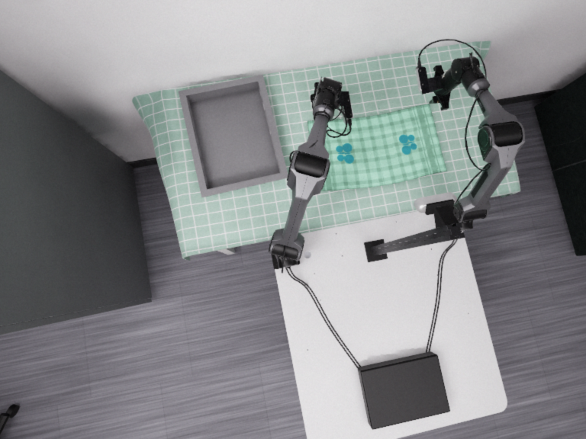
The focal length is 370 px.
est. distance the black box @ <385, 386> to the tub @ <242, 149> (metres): 0.92
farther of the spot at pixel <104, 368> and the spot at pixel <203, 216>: spot at pixel <104, 368>
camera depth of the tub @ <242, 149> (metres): 1.32
